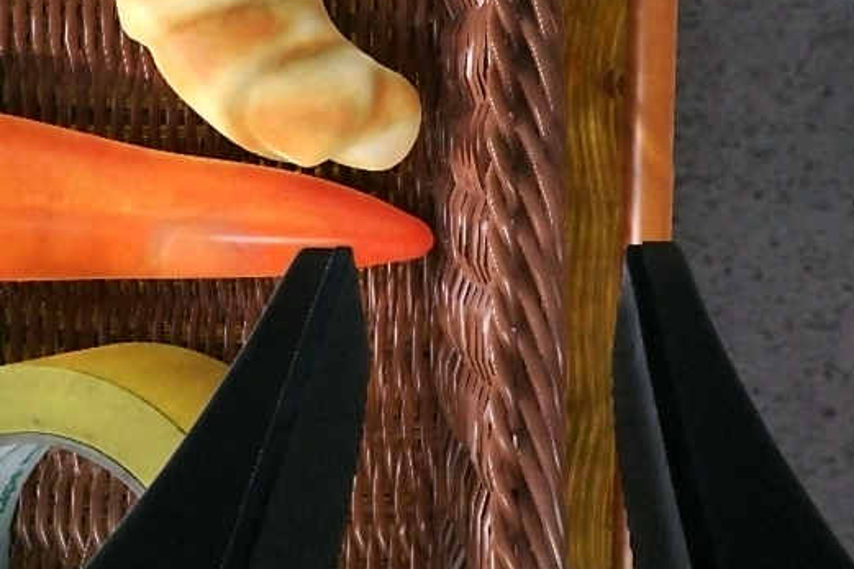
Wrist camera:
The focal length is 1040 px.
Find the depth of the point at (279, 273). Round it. 10 inches
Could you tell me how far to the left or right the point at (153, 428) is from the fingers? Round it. Left by 3 inches
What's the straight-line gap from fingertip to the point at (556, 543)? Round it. 4 inches
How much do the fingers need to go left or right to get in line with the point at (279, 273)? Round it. Left by 2 inches
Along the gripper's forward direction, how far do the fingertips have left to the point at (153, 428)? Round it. 2 inches
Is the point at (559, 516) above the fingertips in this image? No
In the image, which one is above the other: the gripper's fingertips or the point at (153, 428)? The gripper's fingertips
